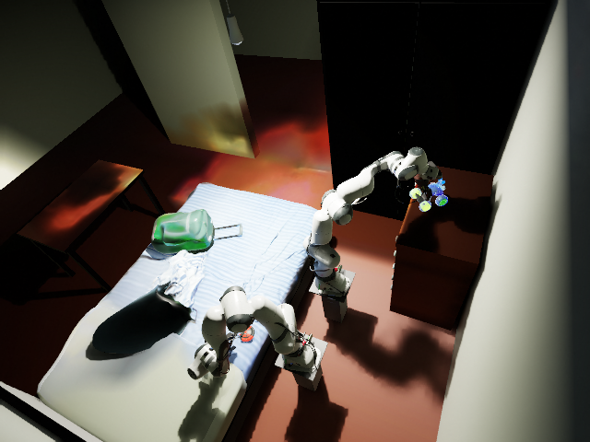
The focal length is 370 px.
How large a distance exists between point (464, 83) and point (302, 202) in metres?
1.77

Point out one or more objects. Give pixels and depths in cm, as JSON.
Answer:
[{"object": "green trolley bag", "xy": [175, 229], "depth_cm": 259.6}]

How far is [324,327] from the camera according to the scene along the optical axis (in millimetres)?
2638

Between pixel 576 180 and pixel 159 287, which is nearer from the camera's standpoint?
pixel 576 180

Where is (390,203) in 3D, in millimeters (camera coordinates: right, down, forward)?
(796, -142, 3053)

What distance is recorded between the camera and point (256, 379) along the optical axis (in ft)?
7.29

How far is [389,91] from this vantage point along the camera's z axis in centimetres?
231.1

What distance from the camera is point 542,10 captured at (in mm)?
1709

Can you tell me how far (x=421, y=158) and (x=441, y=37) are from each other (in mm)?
699

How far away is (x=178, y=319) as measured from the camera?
2291 millimetres

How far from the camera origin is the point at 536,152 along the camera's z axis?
4.329 feet

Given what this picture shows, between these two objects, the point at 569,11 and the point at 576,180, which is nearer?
the point at 576,180

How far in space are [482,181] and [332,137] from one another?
3.583 ft

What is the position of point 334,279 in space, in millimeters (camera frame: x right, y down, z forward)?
(241, 361, 2254)

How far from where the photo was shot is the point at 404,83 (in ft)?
7.32

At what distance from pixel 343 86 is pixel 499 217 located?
1.26 m

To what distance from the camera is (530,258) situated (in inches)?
41.17

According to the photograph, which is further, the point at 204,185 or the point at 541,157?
the point at 204,185
